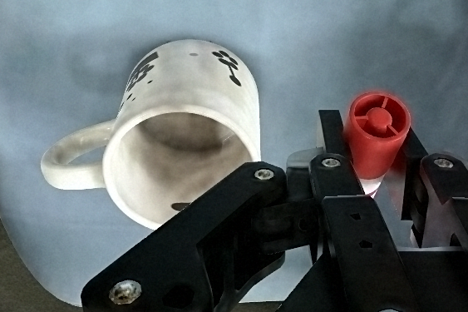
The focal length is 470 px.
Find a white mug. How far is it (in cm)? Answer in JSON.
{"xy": [184, 89], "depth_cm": 26.1}
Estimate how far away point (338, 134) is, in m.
0.149
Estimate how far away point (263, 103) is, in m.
0.361
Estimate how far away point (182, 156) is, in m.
0.358
